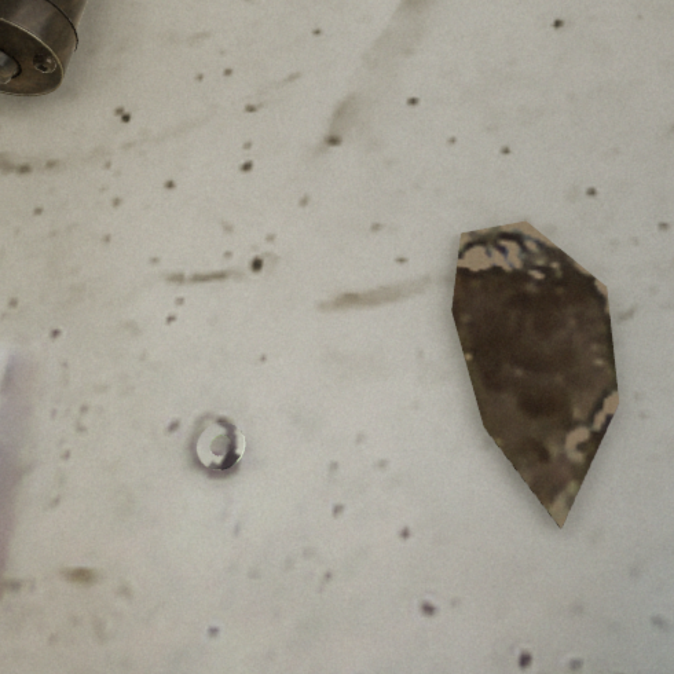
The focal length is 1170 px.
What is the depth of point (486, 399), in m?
0.372
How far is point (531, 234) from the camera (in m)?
0.398
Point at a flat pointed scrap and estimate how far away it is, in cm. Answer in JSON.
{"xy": [544, 402], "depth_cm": 36.9}
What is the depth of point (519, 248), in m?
0.396
